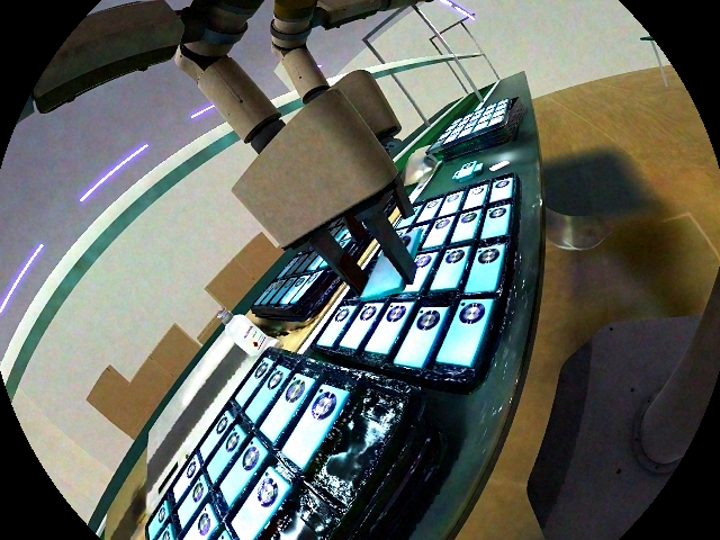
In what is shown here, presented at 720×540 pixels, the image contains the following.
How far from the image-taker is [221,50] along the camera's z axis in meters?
0.142

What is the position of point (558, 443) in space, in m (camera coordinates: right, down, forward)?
(0.433, 0.379, 0.350)

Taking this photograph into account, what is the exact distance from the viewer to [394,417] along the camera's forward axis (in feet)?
0.697

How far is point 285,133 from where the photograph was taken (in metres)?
0.168

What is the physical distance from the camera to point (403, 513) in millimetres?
169

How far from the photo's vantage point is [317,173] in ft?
0.606

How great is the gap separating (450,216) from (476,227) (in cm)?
11.5

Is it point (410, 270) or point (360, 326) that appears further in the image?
point (360, 326)

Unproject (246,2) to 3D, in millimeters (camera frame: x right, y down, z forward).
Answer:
(-85, -201, 104)

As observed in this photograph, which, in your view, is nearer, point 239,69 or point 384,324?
point 239,69

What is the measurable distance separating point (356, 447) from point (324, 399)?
0.080 metres

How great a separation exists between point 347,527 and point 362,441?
8.8 cm

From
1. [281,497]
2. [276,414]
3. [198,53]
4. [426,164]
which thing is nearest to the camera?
[198,53]

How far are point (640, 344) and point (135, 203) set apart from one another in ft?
3.741

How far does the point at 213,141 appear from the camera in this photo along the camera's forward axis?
16.98 inches

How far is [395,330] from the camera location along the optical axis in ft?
1.318

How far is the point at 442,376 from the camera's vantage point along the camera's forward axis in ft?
0.914
